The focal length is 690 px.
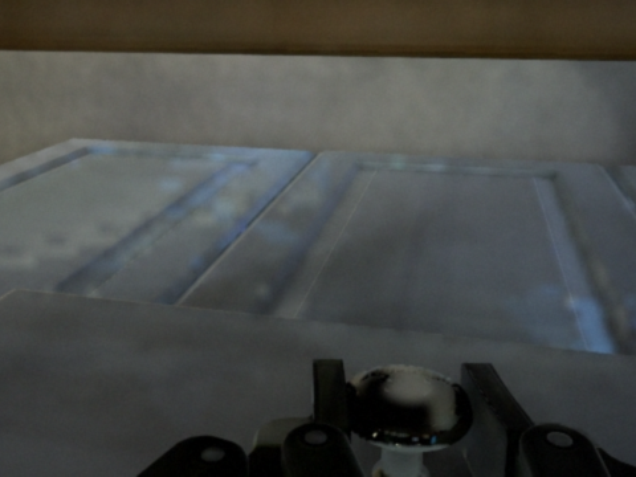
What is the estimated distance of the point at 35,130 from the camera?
1.055 meters

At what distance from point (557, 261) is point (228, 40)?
0.479m

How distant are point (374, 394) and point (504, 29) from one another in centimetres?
10.9

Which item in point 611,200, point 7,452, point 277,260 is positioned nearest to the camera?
point 7,452

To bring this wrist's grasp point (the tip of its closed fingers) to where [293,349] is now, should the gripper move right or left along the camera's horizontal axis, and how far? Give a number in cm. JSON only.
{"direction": "left", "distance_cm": 2.8}

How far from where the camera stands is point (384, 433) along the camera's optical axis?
148 mm

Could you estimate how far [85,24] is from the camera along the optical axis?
0.230 ft

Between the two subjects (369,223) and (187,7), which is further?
(369,223)

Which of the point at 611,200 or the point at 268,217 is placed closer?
the point at 268,217

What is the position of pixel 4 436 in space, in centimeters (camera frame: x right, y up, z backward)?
(-8.3, -5.2, -17.9)

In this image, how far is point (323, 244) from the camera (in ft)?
1.814

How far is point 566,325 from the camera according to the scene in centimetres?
41.2

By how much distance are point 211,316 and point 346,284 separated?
22.5 cm

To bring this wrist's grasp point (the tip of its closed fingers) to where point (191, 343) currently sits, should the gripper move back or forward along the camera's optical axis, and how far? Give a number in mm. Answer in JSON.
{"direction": "forward", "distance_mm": 55}

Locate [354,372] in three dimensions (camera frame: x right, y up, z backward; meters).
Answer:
(0.011, -0.041, -0.212)

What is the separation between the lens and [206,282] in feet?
1.530

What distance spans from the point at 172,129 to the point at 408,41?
978 mm

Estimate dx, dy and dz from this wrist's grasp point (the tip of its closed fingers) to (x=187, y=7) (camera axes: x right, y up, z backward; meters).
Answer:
(-0.033, 0.062, 0.106)

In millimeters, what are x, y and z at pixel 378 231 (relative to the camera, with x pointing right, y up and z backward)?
(49, 6, -570)

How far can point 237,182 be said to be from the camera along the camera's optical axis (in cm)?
72.0

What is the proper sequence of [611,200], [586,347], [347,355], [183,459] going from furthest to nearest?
[611,200] > [586,347] > [347,355] > [183,459]

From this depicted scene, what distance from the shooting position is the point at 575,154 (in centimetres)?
90.2

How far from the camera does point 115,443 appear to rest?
17.7 cm

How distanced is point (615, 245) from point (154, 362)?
0.431 metres

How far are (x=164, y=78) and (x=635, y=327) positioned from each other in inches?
29.77

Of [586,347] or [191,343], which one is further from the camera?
[586,347]

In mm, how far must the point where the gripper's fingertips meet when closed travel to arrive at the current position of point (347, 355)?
51
